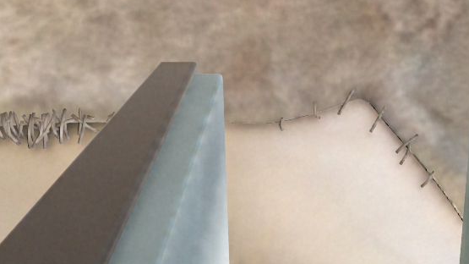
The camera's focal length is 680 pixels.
Does the surface at x=38, y=101 appear on the left or right relative to the tool tip? Answer: Left
